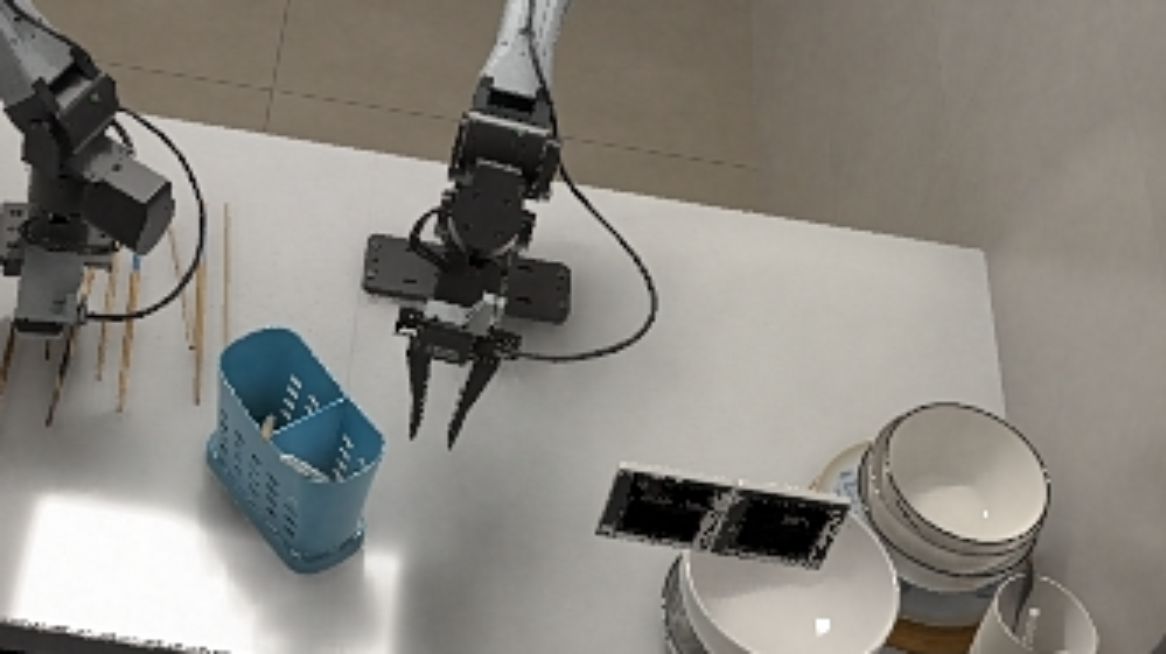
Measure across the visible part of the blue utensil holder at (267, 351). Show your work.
Actual size: about 18.4 cm
Edge pixels: (220, 352), (360, 520)
Apparent size = sqrt((360 - 220)^2 + (520 - 352)^2) = 219 px
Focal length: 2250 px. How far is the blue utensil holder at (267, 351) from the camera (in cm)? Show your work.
Distance = focal length * actual size / apparent size = 2250 * 18.4 / 219 = 189.0 cm
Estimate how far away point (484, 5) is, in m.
3.679
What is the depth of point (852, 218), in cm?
285.5
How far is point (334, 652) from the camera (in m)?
1.873
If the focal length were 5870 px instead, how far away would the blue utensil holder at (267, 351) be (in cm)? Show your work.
Distance = focal length * actual size / apparent size = 5870 * 18.4 / 219 = 493.2 cm
